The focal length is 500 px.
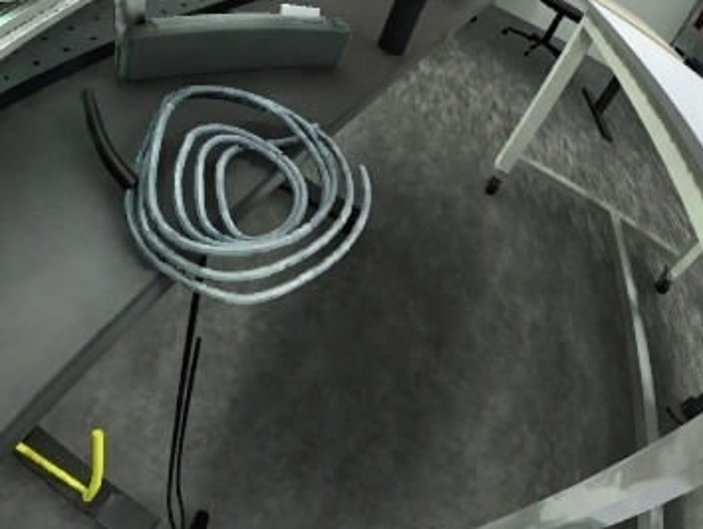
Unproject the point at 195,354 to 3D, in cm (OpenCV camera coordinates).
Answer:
(-17.2, 10.1, 52.8)

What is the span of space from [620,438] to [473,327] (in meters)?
0.573

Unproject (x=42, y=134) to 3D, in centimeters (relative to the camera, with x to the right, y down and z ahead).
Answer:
(-16.8, -7.4, 23.1)

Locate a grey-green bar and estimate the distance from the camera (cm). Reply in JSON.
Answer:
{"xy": [219, 40], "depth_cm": 29.6}

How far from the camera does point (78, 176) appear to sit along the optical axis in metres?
0.222

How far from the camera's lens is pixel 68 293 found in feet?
0.593

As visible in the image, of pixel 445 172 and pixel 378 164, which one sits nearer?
pixel 378 164

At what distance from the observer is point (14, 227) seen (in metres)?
0.189

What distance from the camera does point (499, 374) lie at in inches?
49.40

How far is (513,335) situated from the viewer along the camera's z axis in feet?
4.495

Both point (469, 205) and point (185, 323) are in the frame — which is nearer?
point (185, 323)

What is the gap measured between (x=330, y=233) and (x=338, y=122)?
0.125m

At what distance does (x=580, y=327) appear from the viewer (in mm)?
1510

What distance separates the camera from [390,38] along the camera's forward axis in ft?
1.412

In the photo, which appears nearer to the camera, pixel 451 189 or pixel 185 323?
pixel 185 323

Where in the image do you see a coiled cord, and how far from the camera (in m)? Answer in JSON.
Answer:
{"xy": [149, 176], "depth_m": 0.210}

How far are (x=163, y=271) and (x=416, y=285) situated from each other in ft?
3.892

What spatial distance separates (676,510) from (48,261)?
1.653m

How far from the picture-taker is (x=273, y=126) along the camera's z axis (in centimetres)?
30.3
